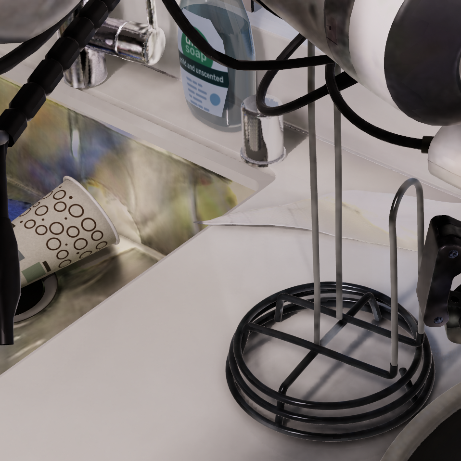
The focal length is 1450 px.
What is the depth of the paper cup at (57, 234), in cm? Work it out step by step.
Physical size ≈ 7.8 cm
Edge pixels: (41, 198), (71, 263)
Apparent size = √((71 - 41)² + (263 - 198)²) = 72 px
Depth = focal length · physical size / apparent size = 1450 · 7.8 / 72 = 157.1 cm
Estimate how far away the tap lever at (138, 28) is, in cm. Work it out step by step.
Physical size ≈ 4.4 cm
Edge pixels: (123, 25), (165, 35)
Apparent size = √((165 - 123)² + (35 - 25)²) = 43 px
Depth = focal length · physical size / apparent size = 1450 · 4.4 / 43 = 148.4 cm
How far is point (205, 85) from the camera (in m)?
1.446
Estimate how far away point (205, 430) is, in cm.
113.3
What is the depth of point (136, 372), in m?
1.189
